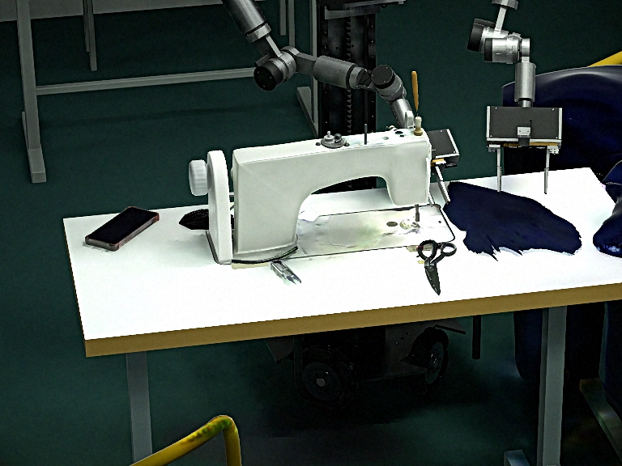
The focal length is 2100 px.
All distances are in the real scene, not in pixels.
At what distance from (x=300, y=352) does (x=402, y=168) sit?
812 millimetres

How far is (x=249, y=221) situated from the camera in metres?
4.429

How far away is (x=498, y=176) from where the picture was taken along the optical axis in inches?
177.45

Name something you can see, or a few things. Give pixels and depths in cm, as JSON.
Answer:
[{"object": "black handled scissors", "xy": [432, 269], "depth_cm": 436.3}, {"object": "black cloth scraps", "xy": [201, 215], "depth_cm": 458.1}, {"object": "white sewing machine handwheel", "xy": [202, 180], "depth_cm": 437.9}, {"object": "black phone", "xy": [118, 235], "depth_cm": 450.9}]

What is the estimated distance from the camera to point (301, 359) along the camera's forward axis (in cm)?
511.1

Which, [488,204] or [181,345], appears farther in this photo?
[488,204]

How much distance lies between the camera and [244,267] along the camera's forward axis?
14.440ft

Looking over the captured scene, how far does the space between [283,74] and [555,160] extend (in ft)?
2.183

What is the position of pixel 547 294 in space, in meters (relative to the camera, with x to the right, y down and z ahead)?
(0.484, 0.127, 4.298)

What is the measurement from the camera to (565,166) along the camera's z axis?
4893mm

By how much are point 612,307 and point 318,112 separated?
90.6cm

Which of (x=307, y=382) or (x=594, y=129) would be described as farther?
(x=307, y=382)

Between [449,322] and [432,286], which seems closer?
[432,286]

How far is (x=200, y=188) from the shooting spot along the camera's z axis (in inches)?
172.64

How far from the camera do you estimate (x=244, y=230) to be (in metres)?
4.436

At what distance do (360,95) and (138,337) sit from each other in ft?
4.257

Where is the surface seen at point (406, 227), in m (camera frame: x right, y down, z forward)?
(0.206, -0.011, 4.551)

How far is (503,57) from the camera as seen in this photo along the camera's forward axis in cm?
455.8
